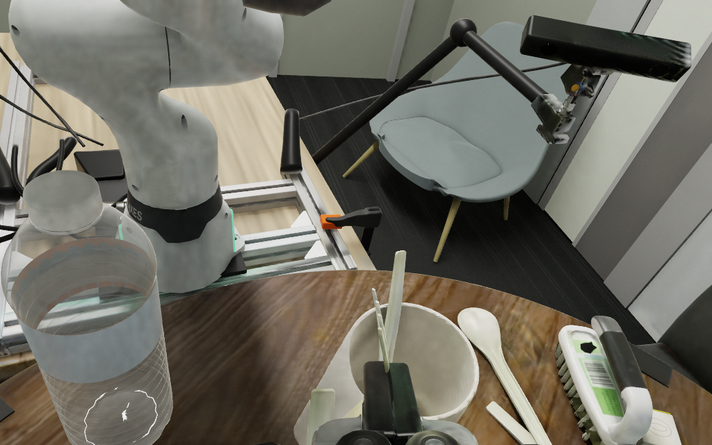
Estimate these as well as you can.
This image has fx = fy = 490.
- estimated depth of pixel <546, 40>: 0.528m
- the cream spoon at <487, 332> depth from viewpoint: 0.426m
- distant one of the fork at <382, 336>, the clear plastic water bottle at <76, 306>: the clear plastic water bottle
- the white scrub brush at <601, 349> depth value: 0.412m
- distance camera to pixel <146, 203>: 0.585m
